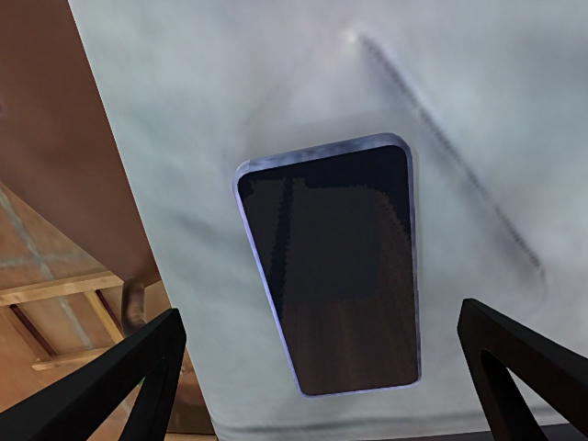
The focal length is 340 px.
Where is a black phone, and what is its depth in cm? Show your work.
Location: (335, 254)
Edge pixels: (263, 286), (416, 255)
Apparent span = √((416 − 263)² + (286 − 255)²) = 156 px
Real span ≈ 7.6 cm
Distance from the camera = focal length × real span ÷ apparent span = 340 × 7.6 ÷ 156 = 16.6 cm
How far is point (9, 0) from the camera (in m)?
0.212
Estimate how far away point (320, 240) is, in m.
0.157
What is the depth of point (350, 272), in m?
0.166
